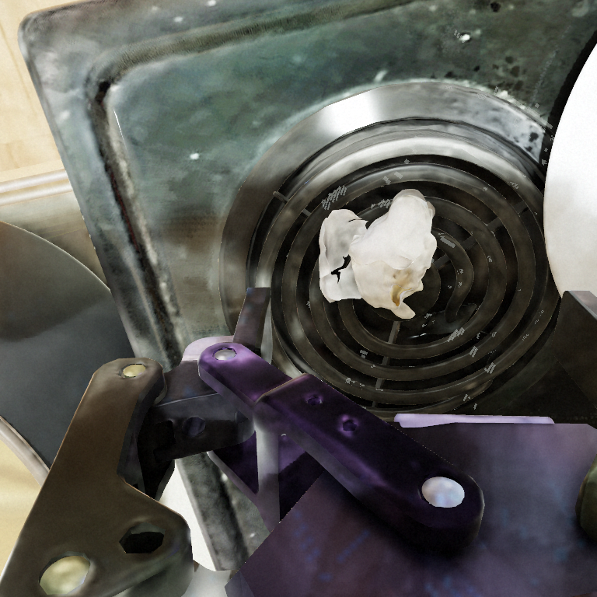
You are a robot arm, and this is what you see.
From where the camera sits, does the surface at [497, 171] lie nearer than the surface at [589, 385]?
nope
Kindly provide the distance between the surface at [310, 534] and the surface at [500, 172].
20.0 cm
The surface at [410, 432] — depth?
9.6 cm
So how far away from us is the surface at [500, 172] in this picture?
23.2 cm
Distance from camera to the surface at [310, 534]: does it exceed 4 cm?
yep
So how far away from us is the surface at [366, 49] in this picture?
22.4 cm
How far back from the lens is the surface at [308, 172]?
24.8 cm
